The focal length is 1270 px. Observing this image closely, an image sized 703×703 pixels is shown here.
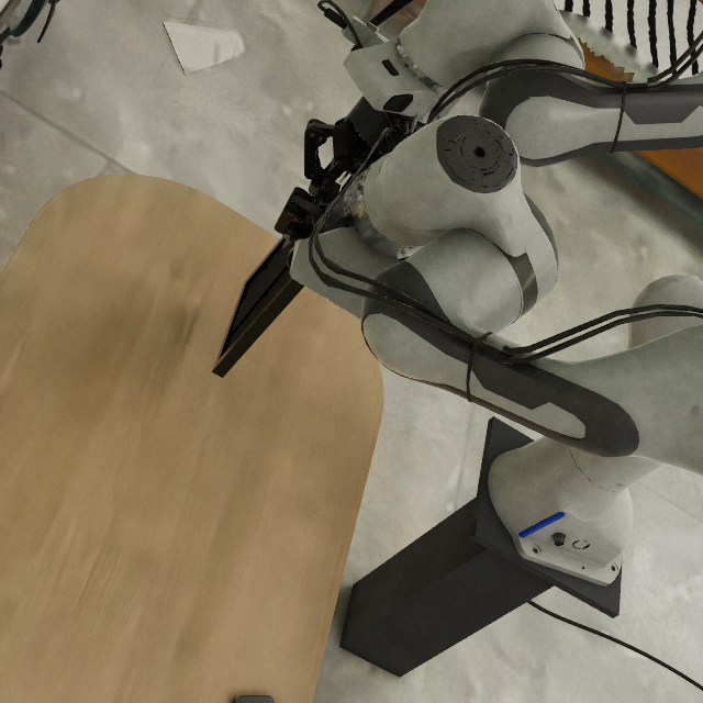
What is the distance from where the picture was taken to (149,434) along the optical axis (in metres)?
1.406

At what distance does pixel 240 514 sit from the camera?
4.646 feet

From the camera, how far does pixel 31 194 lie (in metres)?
2.075

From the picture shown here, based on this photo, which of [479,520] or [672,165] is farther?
[672,165]

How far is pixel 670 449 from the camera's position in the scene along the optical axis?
3.048 feet

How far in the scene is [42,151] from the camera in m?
2.138

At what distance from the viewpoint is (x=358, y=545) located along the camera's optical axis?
6.794ft

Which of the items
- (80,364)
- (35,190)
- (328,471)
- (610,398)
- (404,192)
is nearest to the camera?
(610,398)

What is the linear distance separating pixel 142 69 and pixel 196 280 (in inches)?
37.31

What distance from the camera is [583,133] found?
1.173 m

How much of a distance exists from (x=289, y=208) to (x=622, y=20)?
1.749m

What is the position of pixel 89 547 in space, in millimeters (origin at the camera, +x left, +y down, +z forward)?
(266, 199, 1292)

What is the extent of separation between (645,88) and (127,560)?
69.0 centimetres

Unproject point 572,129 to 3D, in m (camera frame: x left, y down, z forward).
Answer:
(-0.203, -0.204, 1.168)

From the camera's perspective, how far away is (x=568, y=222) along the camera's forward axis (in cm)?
289.8

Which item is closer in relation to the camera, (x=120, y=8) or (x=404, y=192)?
(x=404, y=192)

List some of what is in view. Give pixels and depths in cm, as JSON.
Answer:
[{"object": "paper scrap", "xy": [215, 47], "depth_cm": 252.5}]

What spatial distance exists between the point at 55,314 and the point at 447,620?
757 mm
